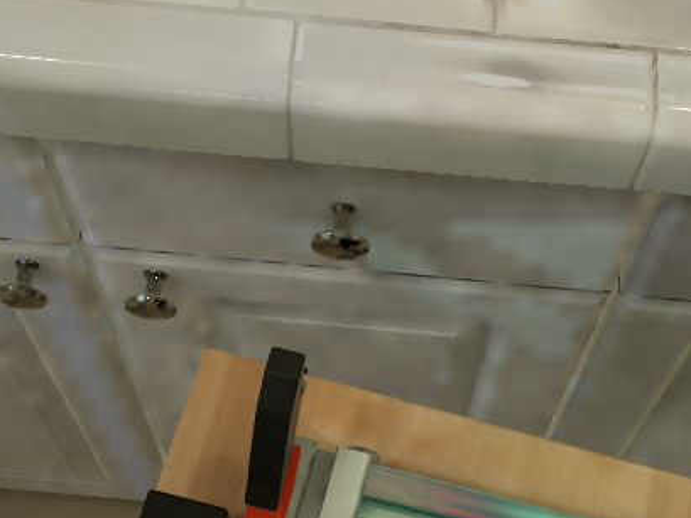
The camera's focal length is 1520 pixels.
**From where this photo was taken, how far away is the spot at (676, 434)?**
Approx. 42.7 in

**Depth estimate for the spot at (663, 377), please.**
Approx. 38.3 in

**Okay, the spot at (184, 137) versus the spot at (565, 402): which one's closer to the camera?**
The spot at (184, 137)

**How much farther away does the spot at (560, 316) sit than the spot at (651, 490)?**
Approx. 10.0 in

